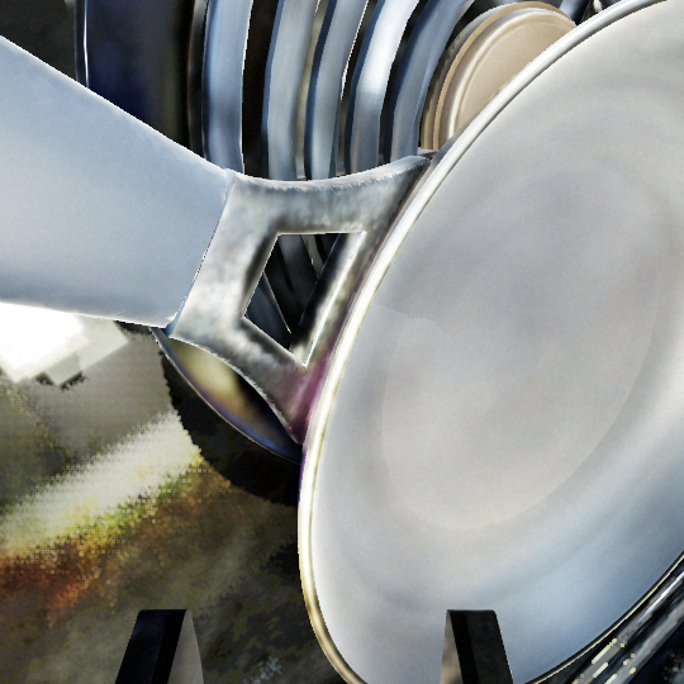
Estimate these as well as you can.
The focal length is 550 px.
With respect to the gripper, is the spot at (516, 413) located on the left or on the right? It's right for the spot at (516, 413).
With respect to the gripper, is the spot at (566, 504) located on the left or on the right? It's right for the spot at (566, 504).
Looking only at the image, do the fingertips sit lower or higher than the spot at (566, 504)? In the image, the fingertips appear lower than the spot at (566, 504).
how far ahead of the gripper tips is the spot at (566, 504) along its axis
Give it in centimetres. Close to 11 centimetres.
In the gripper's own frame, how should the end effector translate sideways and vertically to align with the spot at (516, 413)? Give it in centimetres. It's 6 centimetres right and 2 centimetres down in the gripper's frame.
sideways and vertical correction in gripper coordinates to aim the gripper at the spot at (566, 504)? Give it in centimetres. Aligning the claw with the spot at (566, 504) in the end effector's frame takes 10 centimetres right and 7 centimetres down.
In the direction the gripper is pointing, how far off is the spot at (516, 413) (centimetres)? Around 10 centimetres to go.
